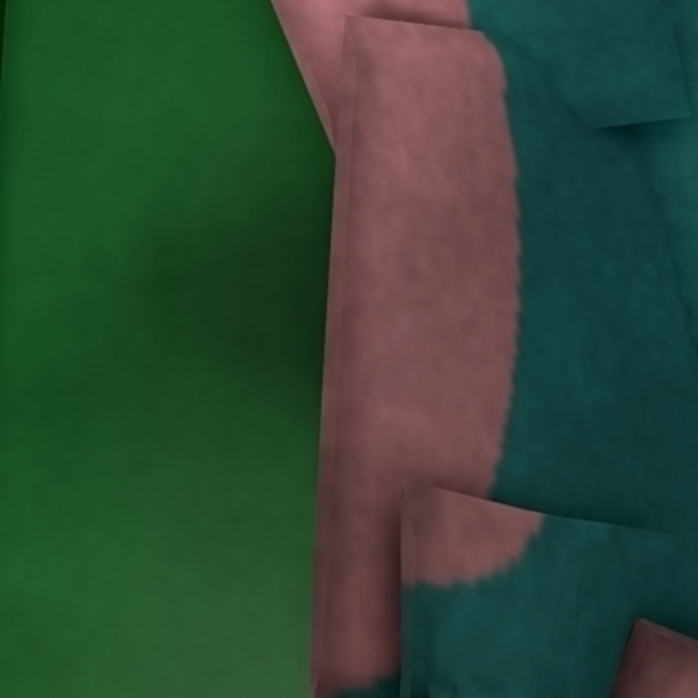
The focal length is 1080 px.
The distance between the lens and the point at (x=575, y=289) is 15.5 cm.
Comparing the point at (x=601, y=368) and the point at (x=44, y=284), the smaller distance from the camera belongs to the point at (x=601, y=368).
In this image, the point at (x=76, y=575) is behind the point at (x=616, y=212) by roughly 2.8 cm.
